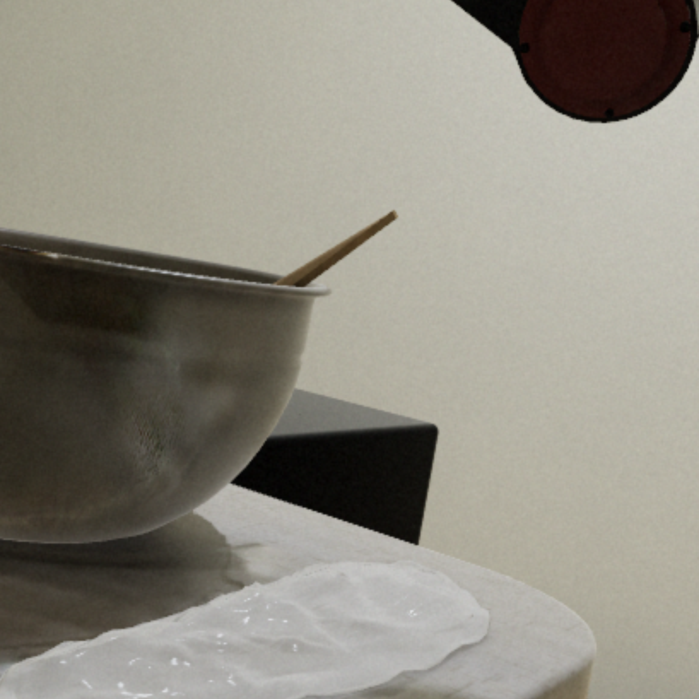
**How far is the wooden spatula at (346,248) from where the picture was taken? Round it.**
20 inches

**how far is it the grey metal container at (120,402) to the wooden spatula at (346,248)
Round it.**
6 inches

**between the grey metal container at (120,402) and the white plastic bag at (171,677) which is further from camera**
the grey metal container

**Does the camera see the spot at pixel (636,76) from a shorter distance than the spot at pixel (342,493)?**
yes

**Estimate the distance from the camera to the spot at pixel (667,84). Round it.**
15 inches

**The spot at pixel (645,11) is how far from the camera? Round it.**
15 inches

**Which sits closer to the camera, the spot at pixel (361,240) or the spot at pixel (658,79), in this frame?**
the spot at pixel (658,79)

